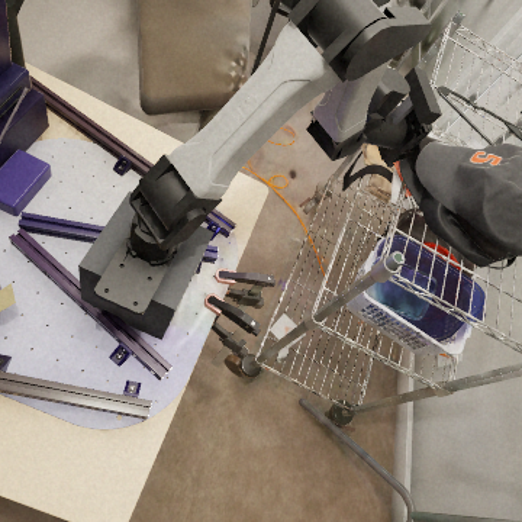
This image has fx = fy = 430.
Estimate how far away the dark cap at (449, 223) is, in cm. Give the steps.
Real size ≈ 25.0 cm
Edges: (404, 182), (501, 269)
Size in pixels = √((501 − 404)² + (269 − 182)²) = 130 px
Depth = focal length × real size / size in pixels = 430 × 25.0 / 130 = 82.7 cm
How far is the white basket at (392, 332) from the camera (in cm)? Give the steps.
Real size ≈ 26.7 cm
Edges: (349, 311), (463, 346)
Size in pixels = √((463 − 349)² + (346 − 311)²) = 119 px
Depth = focal length × real size / size in pixels = 430 × 26.7 / 119 = 96.5 cm
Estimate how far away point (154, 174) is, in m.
0.49
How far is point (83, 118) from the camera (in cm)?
81.7
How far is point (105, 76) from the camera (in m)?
1.38
